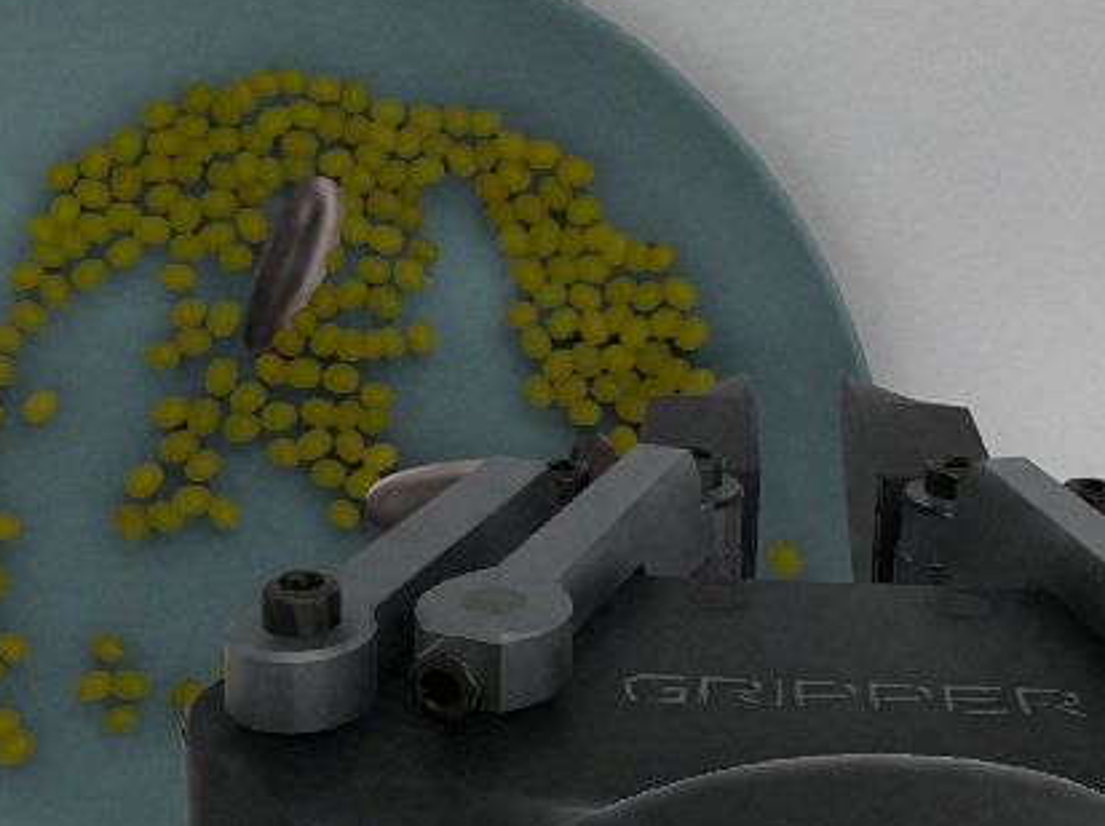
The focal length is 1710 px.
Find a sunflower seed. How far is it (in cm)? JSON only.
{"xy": [303, 207], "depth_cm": 26.1}
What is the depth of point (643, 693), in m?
0.123
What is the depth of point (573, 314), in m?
0.263
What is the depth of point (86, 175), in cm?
26.0
